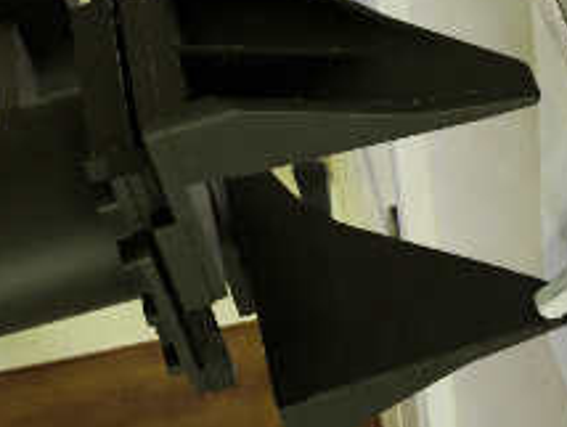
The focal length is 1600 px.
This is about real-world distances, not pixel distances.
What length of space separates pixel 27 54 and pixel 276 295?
0.11m

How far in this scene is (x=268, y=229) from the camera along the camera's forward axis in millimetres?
452

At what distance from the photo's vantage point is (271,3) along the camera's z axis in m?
0.39

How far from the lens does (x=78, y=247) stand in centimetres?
39.1

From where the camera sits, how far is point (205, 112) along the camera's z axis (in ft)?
1.11

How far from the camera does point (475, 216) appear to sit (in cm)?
62.3

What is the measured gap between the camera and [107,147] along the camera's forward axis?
1.222 ft

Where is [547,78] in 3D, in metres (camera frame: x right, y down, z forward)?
(0.064, -0.033, 0.392)

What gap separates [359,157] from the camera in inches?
52.24

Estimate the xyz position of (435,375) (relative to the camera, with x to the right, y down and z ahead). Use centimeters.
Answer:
(3.9, 4.1, 40.9)

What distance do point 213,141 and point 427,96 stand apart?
0.05 m

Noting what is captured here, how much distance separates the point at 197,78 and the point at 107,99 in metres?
0.03

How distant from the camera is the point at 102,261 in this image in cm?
39.4

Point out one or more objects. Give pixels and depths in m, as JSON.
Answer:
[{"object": "light switch toggle", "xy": [565, 295], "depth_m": 0.399}]
